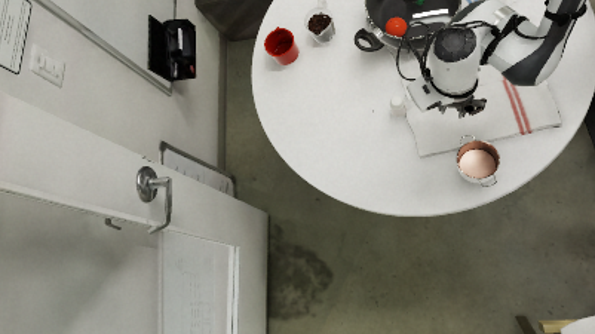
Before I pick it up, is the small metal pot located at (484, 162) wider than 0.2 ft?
yes
